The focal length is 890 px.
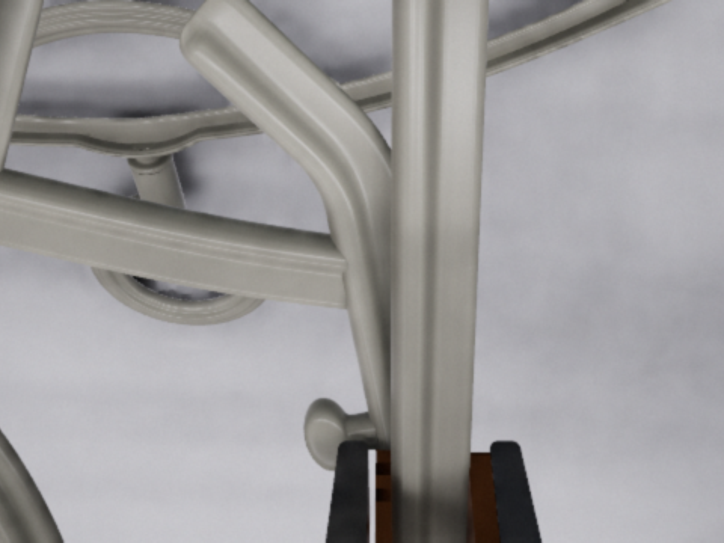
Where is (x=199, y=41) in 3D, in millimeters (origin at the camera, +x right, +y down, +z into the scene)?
(-18, -26, 101)

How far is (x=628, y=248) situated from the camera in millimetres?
309

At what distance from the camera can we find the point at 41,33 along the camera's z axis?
9.20 inches

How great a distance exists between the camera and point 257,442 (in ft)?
1.268

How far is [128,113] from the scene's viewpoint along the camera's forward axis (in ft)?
0.898

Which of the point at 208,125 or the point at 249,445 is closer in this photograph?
the point at 208,125

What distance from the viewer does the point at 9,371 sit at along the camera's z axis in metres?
0.356

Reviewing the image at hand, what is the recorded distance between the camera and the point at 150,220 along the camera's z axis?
110 millimetres

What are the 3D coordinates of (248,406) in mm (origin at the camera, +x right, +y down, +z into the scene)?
(-47, 56, 370)

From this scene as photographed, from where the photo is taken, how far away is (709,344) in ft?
1.123

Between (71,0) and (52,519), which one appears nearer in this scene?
(52,519)

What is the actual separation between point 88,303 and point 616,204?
0.632ft

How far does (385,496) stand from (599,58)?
0.604 feet

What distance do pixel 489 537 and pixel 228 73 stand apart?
2.50 inches

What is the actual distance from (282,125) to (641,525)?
386 millimetres

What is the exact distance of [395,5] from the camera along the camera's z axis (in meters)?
0.093

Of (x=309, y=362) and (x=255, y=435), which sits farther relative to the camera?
(x=255, y=435)
